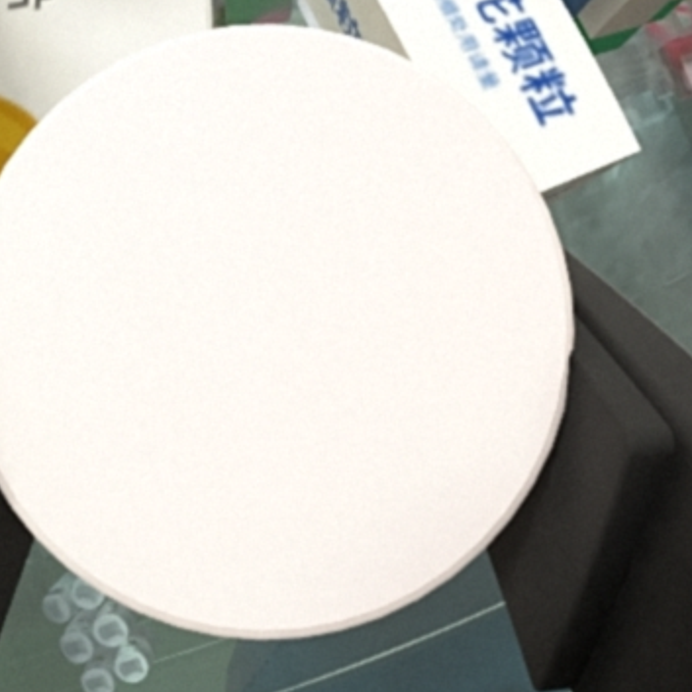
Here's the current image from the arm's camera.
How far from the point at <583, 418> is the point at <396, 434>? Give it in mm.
Just about 12 millimetres.
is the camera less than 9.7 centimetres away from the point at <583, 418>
yes
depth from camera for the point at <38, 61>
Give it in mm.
122 millimetres from the camera.
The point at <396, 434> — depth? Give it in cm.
The camera is 4.5 centimetres from the point at <396, 434>.
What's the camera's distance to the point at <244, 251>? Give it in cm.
The point at <244, 251> sits about 4.4 centimetres away.
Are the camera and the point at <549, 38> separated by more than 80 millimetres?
yes
